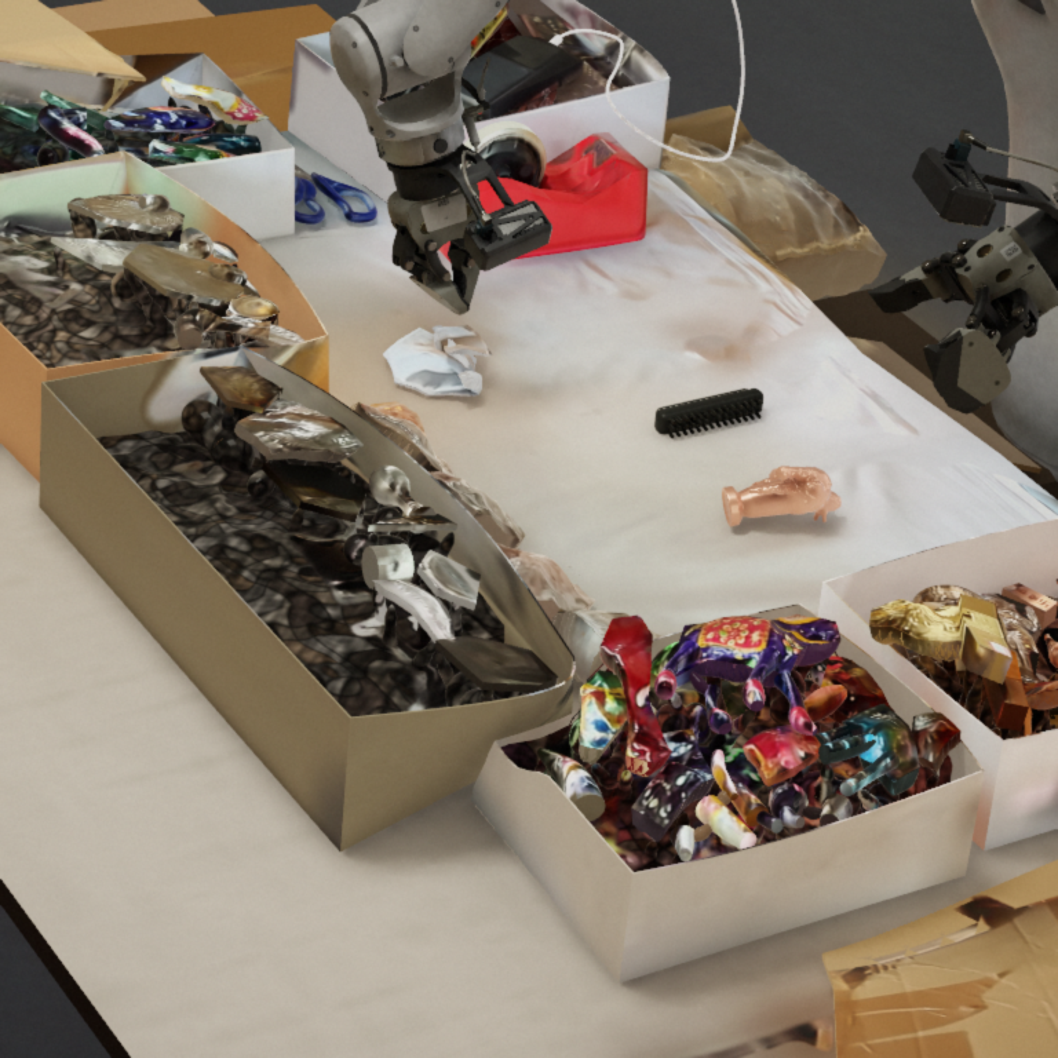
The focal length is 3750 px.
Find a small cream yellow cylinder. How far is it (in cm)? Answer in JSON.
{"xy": [715, 809], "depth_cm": 255.8}
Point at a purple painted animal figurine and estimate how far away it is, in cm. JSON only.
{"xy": [779, 642], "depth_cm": 268.9}
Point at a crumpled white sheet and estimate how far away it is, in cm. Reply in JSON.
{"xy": [433, 353], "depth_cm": 321.1}
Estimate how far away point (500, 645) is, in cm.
270.2
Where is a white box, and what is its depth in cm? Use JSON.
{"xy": [816, 878], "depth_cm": 258.7}
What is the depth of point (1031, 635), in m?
2.854
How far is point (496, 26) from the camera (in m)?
3.609
